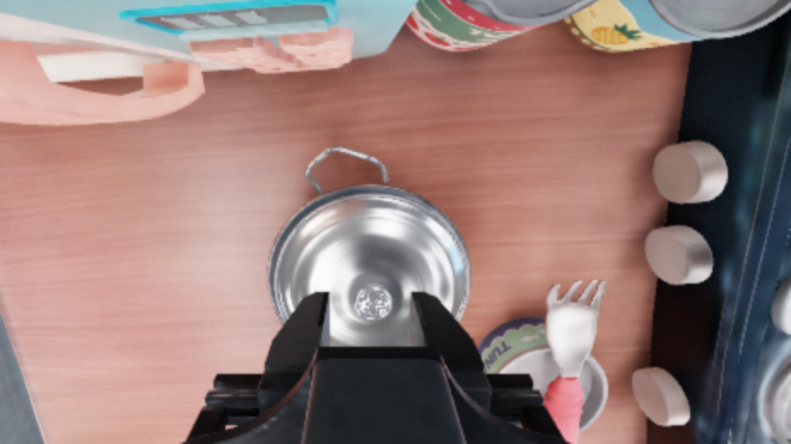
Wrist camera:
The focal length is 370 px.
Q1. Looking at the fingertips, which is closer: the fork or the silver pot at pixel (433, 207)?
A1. the silver pot

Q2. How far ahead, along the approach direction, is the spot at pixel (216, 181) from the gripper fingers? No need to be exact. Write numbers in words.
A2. six centimetres

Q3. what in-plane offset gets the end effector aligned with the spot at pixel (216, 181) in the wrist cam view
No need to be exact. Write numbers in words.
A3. eight centimetres left, four centimetres up

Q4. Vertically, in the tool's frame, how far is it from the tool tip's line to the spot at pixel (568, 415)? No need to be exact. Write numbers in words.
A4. seven centimetres down

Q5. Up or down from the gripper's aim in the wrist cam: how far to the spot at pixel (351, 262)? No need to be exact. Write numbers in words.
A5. two centimetres up

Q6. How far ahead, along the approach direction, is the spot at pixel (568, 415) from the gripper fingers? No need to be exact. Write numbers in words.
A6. one centimetre

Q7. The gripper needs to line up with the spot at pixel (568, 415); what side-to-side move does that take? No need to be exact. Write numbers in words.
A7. ten centimetres right

